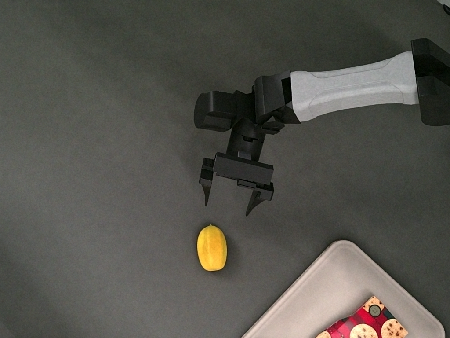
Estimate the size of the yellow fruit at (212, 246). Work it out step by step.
True size ~ 8.1 cm
Edge pixels: (212, 225), (212, 270)
Size in the image = 270 - 225 = 45 px
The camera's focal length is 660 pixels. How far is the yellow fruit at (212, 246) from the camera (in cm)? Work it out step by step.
Distance from the camera = focal length * true size / size in the image = 660 * 8.1 / 45 = 118.8 cm
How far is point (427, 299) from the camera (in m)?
1.195
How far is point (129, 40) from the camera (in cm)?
137.5
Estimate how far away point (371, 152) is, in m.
1.292
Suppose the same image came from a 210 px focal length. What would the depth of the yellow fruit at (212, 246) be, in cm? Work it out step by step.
Distance from the camera = focal length * true size / size in the image = 210 * 8.1 / 45 = 37.8 cm
